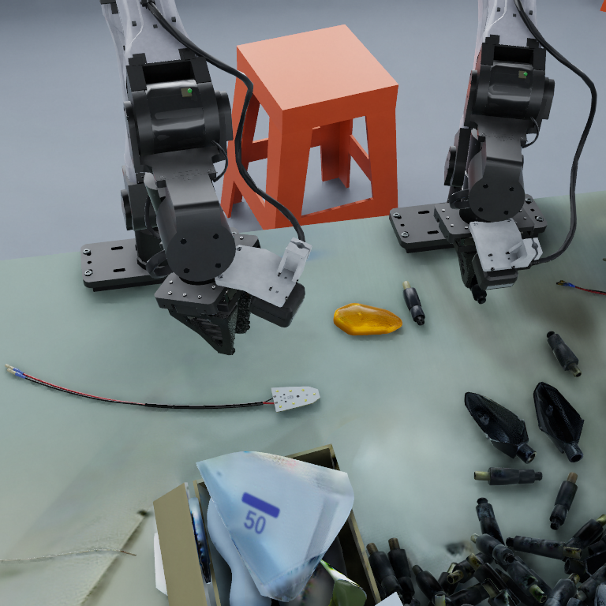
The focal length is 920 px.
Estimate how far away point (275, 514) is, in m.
0.782
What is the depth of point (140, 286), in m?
1.134
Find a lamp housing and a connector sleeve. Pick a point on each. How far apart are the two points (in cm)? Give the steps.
Lamp housing: pixel (511, 427), depth ~ 98.9 cm
Connector sleeve: pixel (509, 478), depth ~ 93.7 cm
Gap across the image ~ 4.8 cm
Depth gap = 98.9 - 93.7 = 5.2 cm
Distance = sqrt(gap across the image**2 + depth gap**2) = sqrt(4.8**2 + 5.2**2) = 7.1 cm
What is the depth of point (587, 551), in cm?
89.8
